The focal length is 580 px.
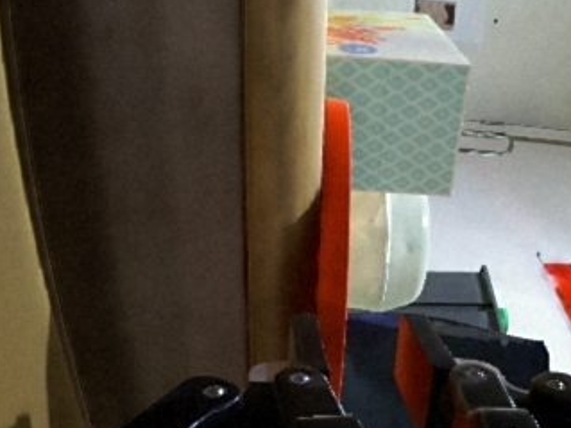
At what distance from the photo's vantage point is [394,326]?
21.55 inches

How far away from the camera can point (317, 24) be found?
161 millimetres

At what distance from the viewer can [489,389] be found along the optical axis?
0.11 m

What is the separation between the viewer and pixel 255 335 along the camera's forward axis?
19.9cm

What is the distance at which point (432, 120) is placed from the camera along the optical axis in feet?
1.51

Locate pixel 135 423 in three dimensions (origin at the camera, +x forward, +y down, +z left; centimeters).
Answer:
(9.8, 3.8, 2.8)

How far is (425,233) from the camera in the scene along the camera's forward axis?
0.69m

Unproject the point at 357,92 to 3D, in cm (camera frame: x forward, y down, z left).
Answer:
(45.3, -9.8, -5.7)

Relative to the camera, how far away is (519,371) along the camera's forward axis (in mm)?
553

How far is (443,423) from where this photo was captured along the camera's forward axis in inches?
5.01

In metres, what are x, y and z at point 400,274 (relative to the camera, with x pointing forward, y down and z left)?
(0.688, 0.073, -0.139)

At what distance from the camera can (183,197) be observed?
0.639 ft
